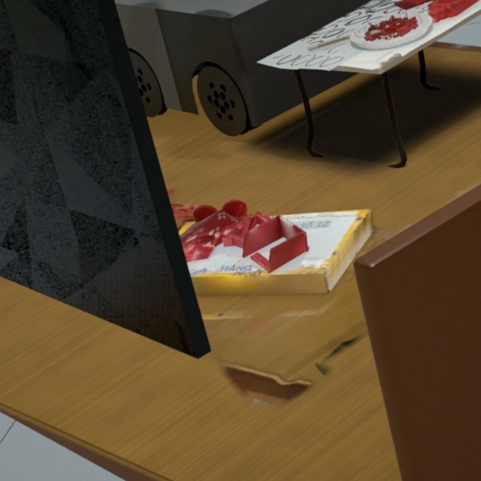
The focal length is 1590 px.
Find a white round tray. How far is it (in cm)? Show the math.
Position in the image: (356, 36)
Edge pixels: (351, 40), (431, 20)
Span in pixels = √((431 - 351)² + (40 - 20)²) = 82 px
True span ≈ 17.8 cm
Depth = focal length × true span / span in pixels = 1590 × 17.8 / 82 = 345.1 cm
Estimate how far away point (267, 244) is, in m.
3.09
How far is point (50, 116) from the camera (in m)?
1.69
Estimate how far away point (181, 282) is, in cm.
164.3
